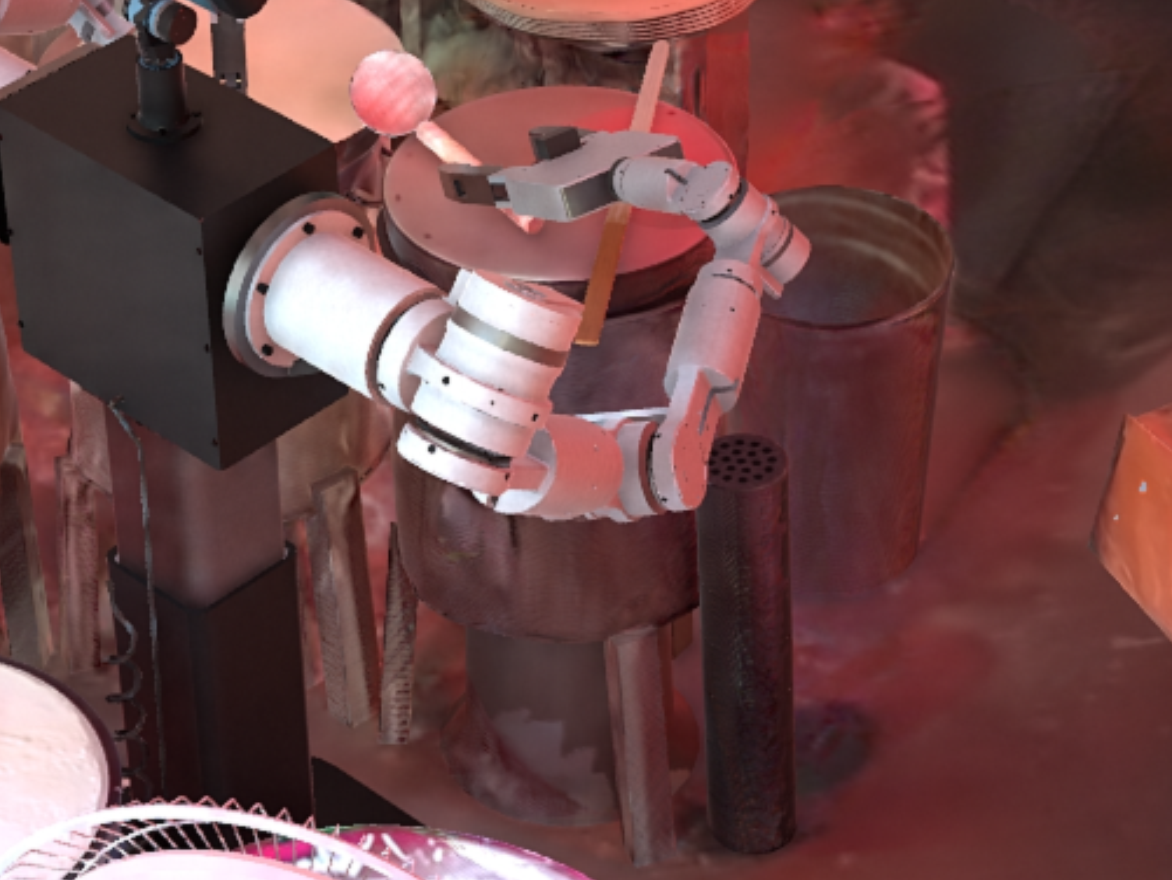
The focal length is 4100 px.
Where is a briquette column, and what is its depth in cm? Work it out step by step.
Position in the image: (756, 593)
Edges: (702, 689), (792, 686)
Apparent size = sqrt((792 - 702)**2 + (689 - 686)**2) = 90 px
Physical size ~ 10.2 cm
Distance = focal length * physical size / apparent size = 4100 * 10.2 / 90 = 464.7 cm
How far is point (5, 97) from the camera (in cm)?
381.4
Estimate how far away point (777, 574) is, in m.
4.533
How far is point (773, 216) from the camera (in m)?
4.030
